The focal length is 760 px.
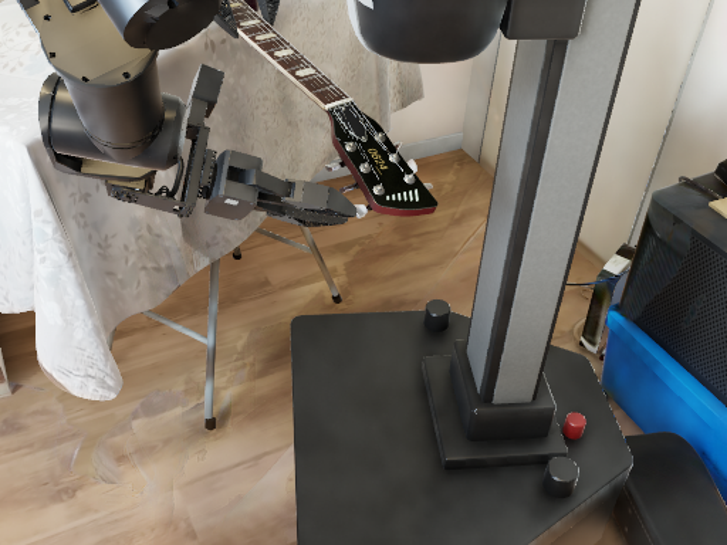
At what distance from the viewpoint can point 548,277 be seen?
1.115m

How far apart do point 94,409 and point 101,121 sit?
1237 millimetres

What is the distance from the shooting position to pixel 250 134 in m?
1.392

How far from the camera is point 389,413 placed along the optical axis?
1404 mm

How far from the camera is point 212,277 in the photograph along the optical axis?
1578 mm

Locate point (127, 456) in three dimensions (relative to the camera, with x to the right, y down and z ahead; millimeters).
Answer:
(-508, 395, 1631)

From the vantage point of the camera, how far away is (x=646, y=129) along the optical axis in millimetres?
1931

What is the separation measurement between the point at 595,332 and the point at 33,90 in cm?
140.7

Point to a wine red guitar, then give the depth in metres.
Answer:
(367, 146), 0.963 metres

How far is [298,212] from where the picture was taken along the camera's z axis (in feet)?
3.008

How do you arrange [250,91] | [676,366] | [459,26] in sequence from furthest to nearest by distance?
[676,366] → [250,91] → [459,26]

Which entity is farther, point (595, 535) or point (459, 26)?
point (595, 535)

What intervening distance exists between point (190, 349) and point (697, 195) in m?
1.215

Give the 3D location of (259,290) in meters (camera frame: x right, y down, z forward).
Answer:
(-0.285, 0.048, 2.073)

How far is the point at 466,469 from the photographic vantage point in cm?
131.4

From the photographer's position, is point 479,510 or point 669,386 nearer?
point 479,510

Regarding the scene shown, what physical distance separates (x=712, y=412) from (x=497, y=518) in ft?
1.870

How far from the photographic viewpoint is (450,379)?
143.4 cm
